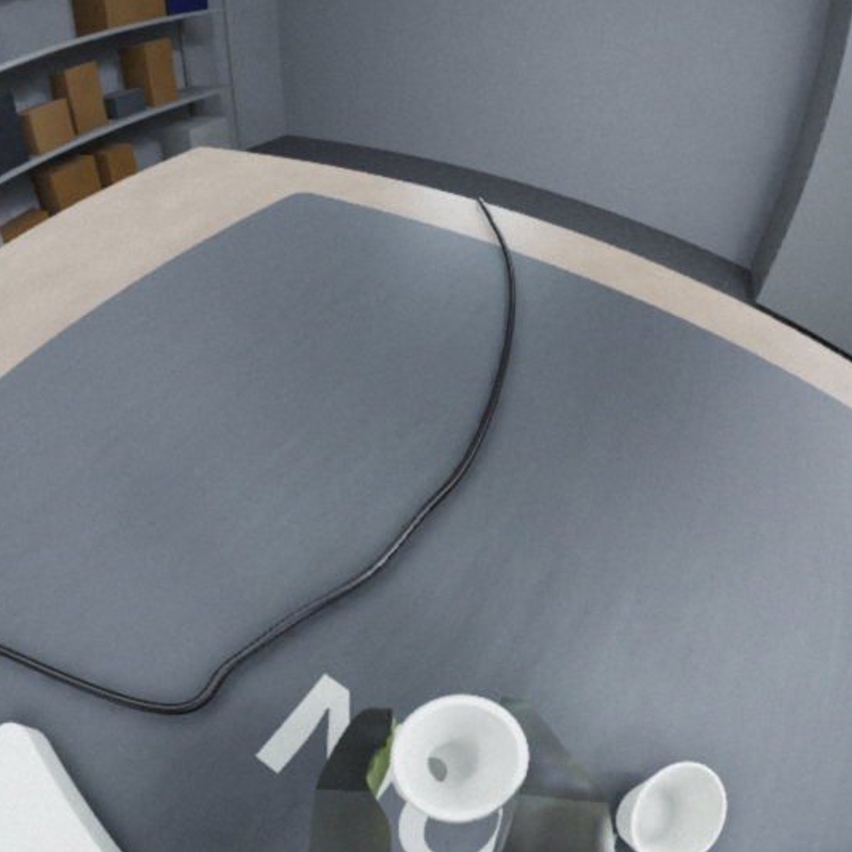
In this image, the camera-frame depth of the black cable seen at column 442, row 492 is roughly 20.2 cm.
